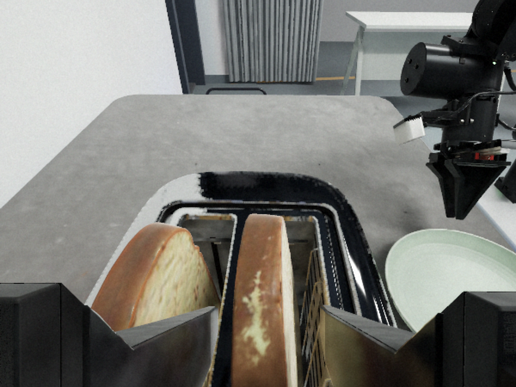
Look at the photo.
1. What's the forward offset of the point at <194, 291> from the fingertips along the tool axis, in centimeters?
4.9 cm
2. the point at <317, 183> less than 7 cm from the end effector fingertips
no
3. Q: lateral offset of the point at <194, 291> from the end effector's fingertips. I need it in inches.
left by 1.6 in
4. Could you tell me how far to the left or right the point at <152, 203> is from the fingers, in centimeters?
left by 8.1 cm
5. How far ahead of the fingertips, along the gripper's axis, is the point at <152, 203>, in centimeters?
8.8 cm
